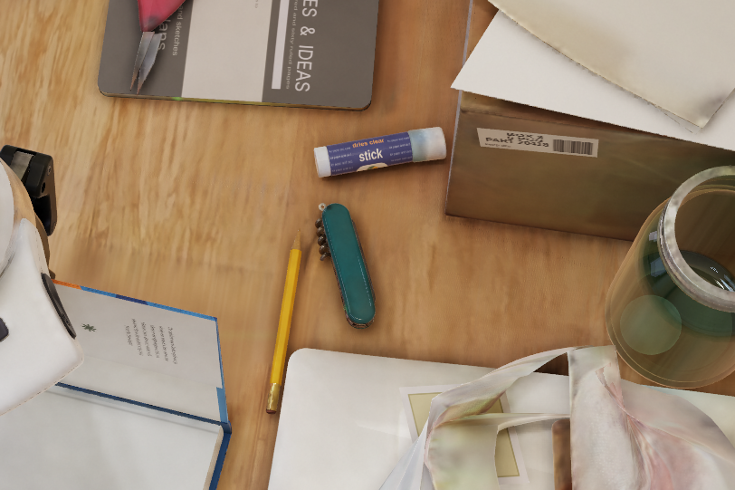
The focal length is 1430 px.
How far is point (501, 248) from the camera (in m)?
1.007
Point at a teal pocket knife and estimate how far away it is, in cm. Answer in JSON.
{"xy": [332, 221], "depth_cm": 100.4}
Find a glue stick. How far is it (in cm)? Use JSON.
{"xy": [429, 143], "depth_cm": 101.5}
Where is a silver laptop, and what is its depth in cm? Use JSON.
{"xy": [357, 416], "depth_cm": 95.1}
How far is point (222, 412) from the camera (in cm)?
91.8
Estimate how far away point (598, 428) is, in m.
0.900
